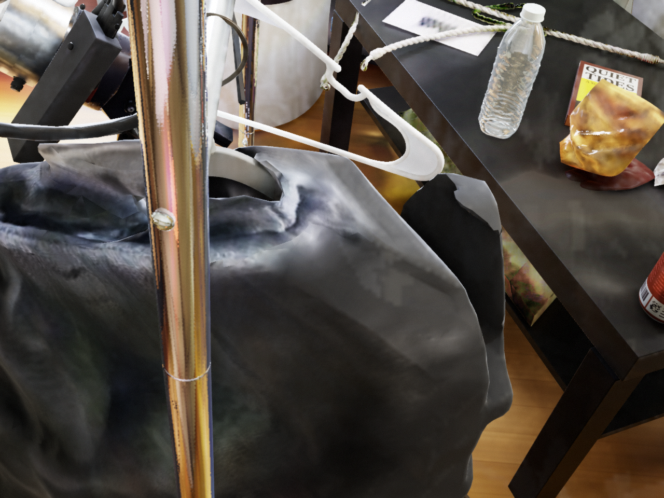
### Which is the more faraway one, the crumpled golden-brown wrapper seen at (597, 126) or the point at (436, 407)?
the crumpled golden-brown wrapper seen at (597, 126)

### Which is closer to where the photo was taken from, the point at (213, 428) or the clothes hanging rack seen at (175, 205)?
the clothes hanging rack seen at (175, 205)

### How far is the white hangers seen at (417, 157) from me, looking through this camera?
roughly 64.0 centimeters

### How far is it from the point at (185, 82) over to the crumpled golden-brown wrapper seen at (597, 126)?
roughly 84.7 centimeters

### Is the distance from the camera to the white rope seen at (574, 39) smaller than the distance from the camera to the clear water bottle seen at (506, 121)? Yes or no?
no

